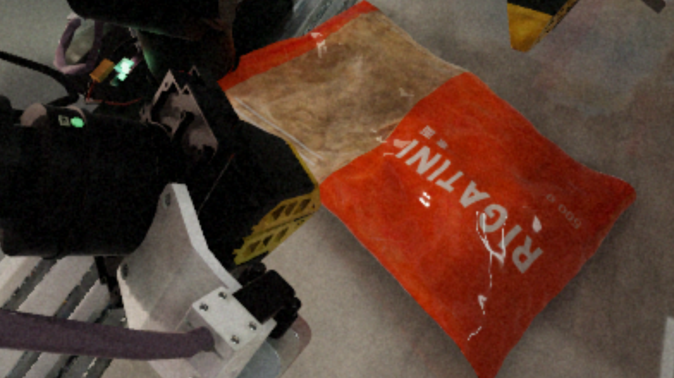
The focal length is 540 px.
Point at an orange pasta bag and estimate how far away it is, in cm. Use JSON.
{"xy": [415, 134], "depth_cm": 37.0}
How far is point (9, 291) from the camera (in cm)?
33.3
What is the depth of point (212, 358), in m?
0.163
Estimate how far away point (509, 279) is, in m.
0.322
